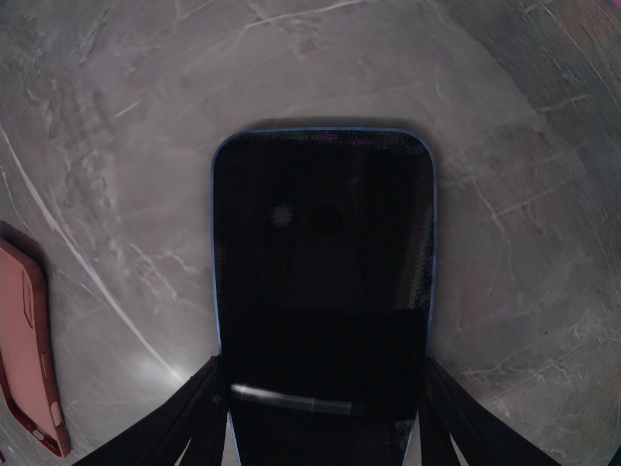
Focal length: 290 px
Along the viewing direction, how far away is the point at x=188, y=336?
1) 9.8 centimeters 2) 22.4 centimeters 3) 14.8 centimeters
1) 9.8 centimeters

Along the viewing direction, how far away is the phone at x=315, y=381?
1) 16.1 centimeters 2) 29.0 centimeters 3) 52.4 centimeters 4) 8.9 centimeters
4) 8.9 centimeters

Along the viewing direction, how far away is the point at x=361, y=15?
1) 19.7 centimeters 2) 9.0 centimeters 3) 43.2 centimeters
2) 9.0 centimeters

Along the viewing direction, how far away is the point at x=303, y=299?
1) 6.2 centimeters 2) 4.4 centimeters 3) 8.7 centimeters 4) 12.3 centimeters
3) 8.7 centimeters

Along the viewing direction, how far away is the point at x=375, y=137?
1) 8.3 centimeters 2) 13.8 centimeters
1) 8.3 centimeters

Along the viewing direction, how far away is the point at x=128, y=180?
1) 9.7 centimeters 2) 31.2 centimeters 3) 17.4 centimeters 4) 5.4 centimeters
1) 9.7 centimeters

